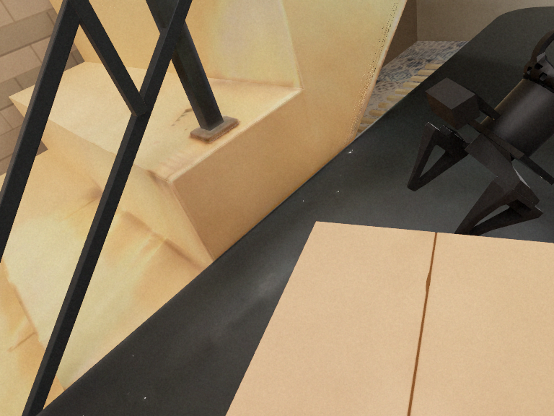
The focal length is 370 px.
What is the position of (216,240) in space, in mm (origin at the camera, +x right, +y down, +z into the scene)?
(-105, 57, 637)

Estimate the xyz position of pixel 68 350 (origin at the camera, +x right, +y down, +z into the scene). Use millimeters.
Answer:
(-362, 248, 634)

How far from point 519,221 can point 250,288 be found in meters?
0.372

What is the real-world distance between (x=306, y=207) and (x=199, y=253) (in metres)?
0.218

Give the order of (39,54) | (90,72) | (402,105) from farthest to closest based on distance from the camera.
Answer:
(39,54) > (90,72) > (402,105)

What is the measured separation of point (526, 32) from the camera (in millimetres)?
1019

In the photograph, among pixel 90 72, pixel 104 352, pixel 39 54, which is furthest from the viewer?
pixel 39 54

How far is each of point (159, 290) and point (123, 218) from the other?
30.8 centimetres

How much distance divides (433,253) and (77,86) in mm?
1214

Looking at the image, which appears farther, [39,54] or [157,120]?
[39,54]

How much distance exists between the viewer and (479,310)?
0.876ft

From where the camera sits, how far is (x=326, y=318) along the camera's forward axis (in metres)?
0.295

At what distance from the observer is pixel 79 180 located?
1154mm

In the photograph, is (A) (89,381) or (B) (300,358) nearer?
(B) (300,358)

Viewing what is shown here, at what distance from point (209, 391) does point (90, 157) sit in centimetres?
61.9

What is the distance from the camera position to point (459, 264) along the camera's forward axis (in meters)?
0.300

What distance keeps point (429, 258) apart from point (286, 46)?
1.521ft

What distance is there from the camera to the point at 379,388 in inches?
9.61

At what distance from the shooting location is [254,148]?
0.630 meters

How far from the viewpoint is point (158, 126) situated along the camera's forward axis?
2.334 ft

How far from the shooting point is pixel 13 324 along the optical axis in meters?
1.064

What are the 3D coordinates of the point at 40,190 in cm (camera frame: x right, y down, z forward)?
(-76.2, -5.7, 117.8)

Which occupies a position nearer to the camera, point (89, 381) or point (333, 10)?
point (89, 381)
